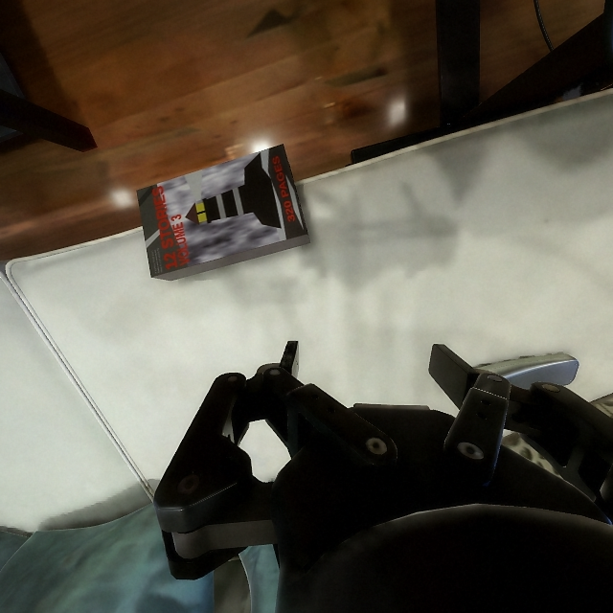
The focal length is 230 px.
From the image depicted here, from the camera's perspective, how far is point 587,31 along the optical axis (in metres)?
0.254

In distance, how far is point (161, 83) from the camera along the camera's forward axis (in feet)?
2.039

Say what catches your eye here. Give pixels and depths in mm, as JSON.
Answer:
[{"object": "book", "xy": [191, 228], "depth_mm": 243}]

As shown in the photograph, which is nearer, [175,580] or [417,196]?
[417,196]

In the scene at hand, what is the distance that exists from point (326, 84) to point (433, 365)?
77.6cm

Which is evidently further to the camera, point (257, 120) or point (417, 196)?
point (257, 120)

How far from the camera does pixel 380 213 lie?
0.253 metres

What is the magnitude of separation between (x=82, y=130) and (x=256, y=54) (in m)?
0.519

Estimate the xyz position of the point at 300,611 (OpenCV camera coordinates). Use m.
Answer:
(-0.001, 0.046, 0.035)

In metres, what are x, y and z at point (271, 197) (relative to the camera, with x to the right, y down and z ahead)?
(-0.036, -0.111, 0.235)

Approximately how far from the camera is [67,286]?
0.305m

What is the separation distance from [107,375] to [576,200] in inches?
24.21

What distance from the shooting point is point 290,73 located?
0.604 meters

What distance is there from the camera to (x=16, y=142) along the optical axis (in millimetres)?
679

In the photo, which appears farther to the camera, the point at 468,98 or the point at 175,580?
the point at 468,98

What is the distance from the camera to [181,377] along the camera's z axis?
326 mm

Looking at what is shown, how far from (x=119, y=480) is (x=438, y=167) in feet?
2.322

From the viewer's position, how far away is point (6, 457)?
0.401 m
